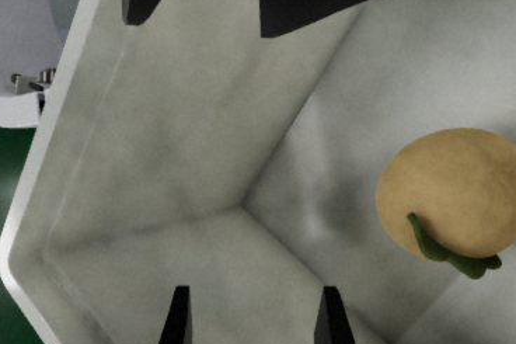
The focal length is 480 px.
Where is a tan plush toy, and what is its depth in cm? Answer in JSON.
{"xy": [418, 205], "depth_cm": 25.6}
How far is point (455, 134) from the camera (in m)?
0.27
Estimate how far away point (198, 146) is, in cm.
32.8
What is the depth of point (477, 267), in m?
0.27
